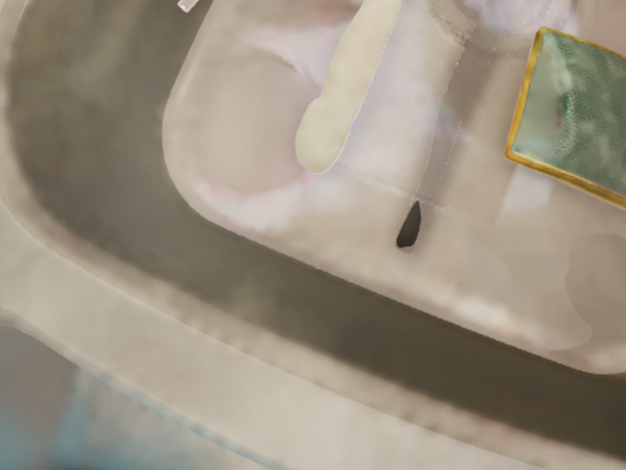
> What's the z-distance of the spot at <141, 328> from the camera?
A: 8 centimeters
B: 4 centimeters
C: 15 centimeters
C
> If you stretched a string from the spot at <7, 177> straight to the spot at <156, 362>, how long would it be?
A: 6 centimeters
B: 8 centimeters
B
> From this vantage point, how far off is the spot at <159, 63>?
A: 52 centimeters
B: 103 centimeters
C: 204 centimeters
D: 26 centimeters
D
